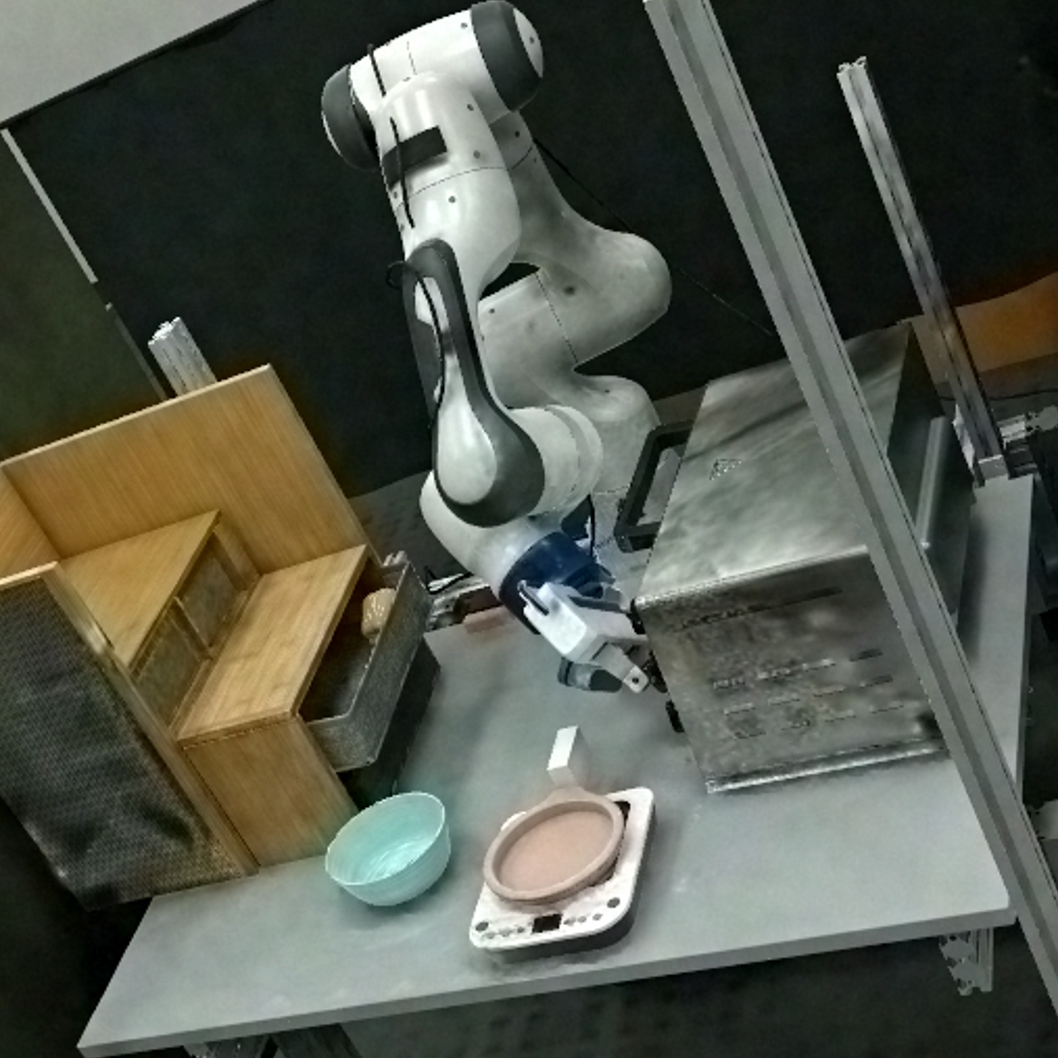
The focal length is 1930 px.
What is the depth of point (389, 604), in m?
2.028
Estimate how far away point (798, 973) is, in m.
2.778
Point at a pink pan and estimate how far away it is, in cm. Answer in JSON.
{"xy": [531, 867], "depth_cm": 171.4}
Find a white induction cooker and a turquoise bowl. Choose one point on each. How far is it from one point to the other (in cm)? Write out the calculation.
White induction cooker: at (495, 917), depth ≈ 168.7 cm
Turquoise bowl: at (395, 867), depth ≈ 187.5 cm
Offset across the image ≈ 8.9 cm
Depth offset = 187.5 - 168.7 = 18.8 cm
Distance = sqrt(offset across the image^2 + depth offset^2) = sqrt(8.9^2 + 18.8^2) = 20.8 cm
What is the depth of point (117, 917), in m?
2.264
